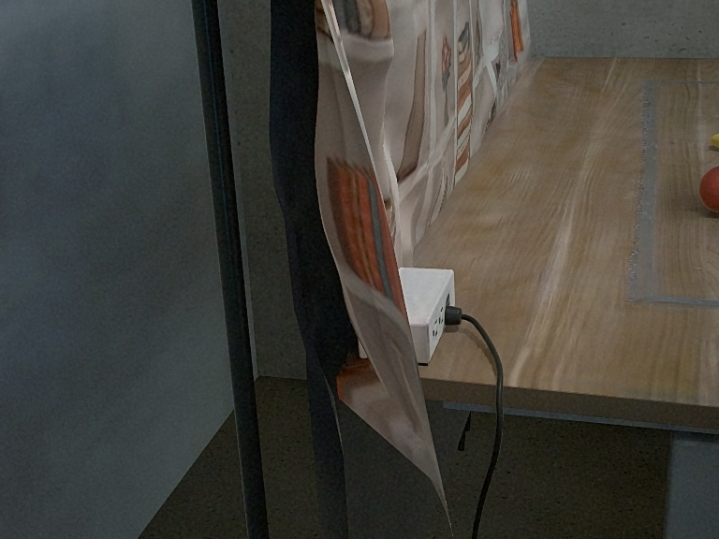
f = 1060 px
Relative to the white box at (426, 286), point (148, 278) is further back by 1.10m.
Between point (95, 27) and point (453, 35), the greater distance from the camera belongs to point (95, 27).
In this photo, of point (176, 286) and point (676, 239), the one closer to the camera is point (676, 239).
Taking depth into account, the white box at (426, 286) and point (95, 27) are 1.10m apart.
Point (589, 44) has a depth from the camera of 2.30m.
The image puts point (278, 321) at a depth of 2.78m.
